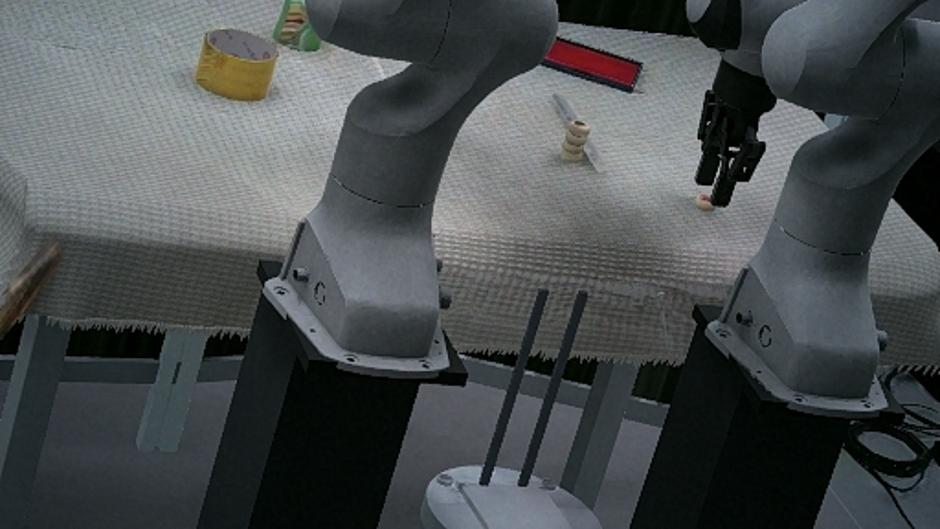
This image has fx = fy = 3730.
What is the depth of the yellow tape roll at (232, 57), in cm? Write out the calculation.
Real size ≈ 8.5 cm
Edge pixels: (200, 55), (273, 74)
Apparent size = √((273 - 200)² + (74 - 55)²) = 75 px
Depth = focal length × real size / apparent size = 3730 × 8.5 / 75 = 422.7 cm
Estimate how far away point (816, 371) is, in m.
3.89
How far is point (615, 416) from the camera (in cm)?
493.9
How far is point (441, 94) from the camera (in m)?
3.68
